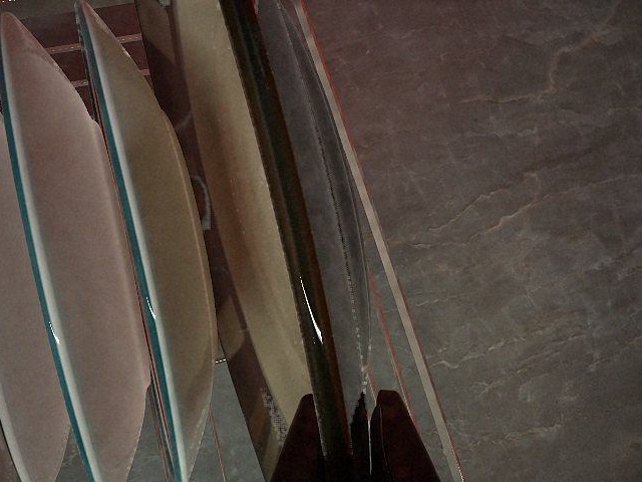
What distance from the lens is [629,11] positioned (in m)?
0.447

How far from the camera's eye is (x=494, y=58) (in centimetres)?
41.6

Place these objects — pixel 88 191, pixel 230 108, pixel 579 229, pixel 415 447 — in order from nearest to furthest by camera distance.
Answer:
pixel 415 447 < pixel 88 191 < pixel 230 108 < pixel 579 229

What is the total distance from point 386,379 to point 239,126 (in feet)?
0.720

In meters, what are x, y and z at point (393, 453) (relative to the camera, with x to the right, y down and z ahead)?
(0.011, 0.032, 0.080)

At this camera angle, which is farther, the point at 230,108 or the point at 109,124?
the point at 230,108

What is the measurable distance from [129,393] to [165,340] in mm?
45

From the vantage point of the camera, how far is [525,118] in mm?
407

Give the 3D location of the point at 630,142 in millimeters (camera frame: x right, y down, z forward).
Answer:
(245, -78, 415)

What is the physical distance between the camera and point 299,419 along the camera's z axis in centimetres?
9.1

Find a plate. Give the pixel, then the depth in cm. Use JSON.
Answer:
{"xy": [85, 252], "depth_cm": 15.0}

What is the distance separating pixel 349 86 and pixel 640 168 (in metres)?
0.237

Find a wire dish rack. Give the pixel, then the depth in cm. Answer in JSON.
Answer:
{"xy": [453, 467], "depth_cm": 23.3}

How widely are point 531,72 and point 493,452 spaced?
288mm

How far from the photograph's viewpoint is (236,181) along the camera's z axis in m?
0.216

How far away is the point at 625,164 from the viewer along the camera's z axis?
1.343 feet

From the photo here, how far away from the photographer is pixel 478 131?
1.307 ft

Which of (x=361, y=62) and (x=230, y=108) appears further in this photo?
(x=361, y=62)

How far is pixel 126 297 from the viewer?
17.3 centimetres
